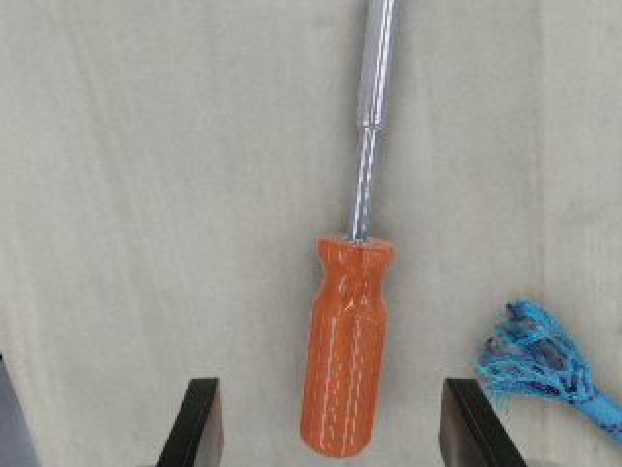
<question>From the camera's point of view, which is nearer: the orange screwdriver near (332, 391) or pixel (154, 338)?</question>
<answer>Out of the orange screwdriver near (332, 391) and pixel (154, 338), closest to the camera is the orange screwdriver near (332, 391).</answer>
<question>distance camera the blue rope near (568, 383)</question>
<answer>The z-distance from the camera to the blue rope near (568, 383) is 218 mm.</answer>
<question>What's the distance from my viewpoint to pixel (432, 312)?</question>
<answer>Relative to the camera, pixel (432, 312) sits at a depth of 230 mm.</answer>
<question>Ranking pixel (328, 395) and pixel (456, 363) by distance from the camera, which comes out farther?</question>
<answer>When pixel (328, 395) and pixel (456, 363) are compared by camera distance, the farther is pixel (456, 363).</answer>
